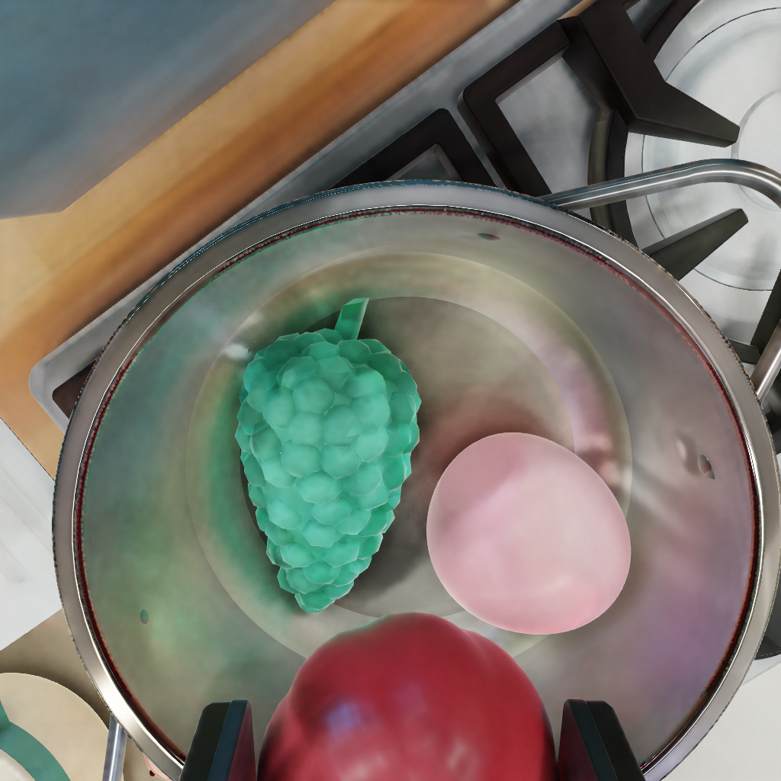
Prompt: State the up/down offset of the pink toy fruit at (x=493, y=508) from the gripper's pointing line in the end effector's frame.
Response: 2.4 centimeters up

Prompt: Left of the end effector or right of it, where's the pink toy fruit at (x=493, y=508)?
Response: right

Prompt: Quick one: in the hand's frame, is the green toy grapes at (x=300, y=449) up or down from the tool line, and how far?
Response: 3.7 centimeters up

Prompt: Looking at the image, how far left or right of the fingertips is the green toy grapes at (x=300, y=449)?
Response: 2.1 centimeters left

